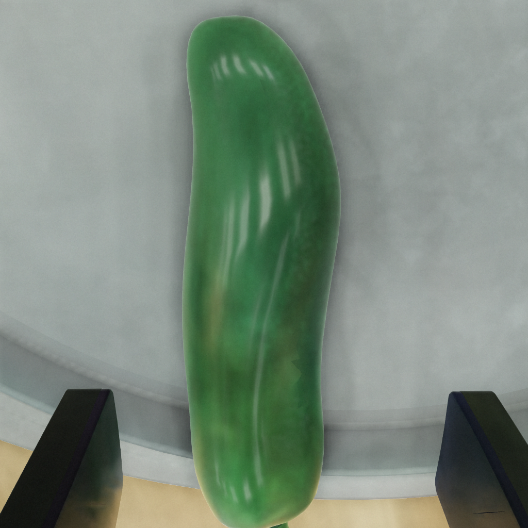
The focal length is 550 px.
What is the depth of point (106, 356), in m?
0.136
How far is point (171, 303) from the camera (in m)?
0.130
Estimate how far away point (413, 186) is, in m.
0.118
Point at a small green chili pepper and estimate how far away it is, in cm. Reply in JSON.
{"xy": [263, 254], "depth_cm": 9.4}
